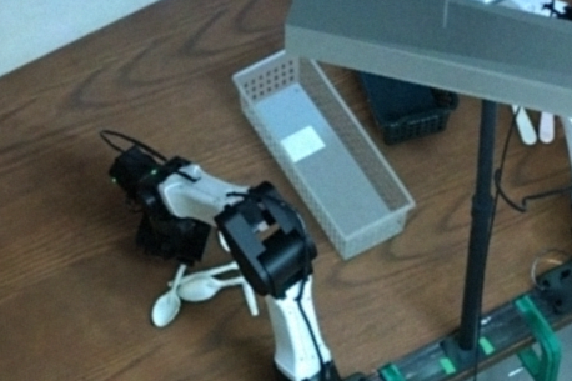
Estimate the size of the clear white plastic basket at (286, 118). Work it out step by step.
Actual size ~ 34.2 cm
Edge pixels: (262, 60), (385, 239)
Size in pixels = sqrt((385 - 262)**2 + (239 - 60)**2) = 217 px
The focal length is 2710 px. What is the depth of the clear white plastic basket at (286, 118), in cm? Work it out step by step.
Distance from the camera = focal length * actual size / size in pixels = 2710 * 34.2 / 217 = 427.1 cm
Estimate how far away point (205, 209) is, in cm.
367.4
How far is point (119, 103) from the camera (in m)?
4.202
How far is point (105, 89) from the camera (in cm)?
421.2
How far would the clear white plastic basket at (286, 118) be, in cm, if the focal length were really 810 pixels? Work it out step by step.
Distance from the camera = focal length * actual size / size in pixels = 810 * 34.2 / 217 = 127.7 cm
